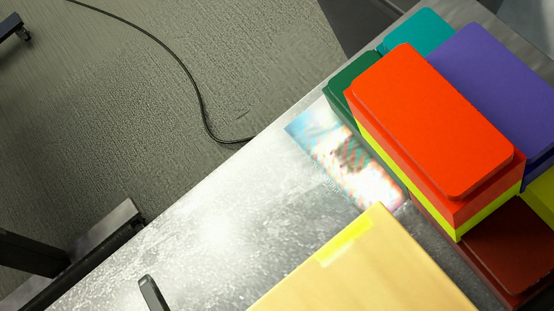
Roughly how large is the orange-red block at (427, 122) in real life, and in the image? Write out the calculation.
Actual size ≈ 19.6 cm
Edge pixels: (375, 63), (495, 199)
Size in the image = √((495 - 375)² + (199 - 63)²) = 181 px
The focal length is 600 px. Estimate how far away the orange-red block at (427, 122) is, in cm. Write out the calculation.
Distance from the camera = focal length × actual size / size in the image = 600 × 19.6 / 181 = 65.0 cm
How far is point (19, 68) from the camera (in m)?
2.355
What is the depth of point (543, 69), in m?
0.829
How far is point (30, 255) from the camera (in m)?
1.695
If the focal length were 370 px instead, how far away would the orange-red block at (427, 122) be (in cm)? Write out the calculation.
Distance from the camera = focal length × actual size / size in the image = 370 × 19.6 / 181 = 40.1 cm
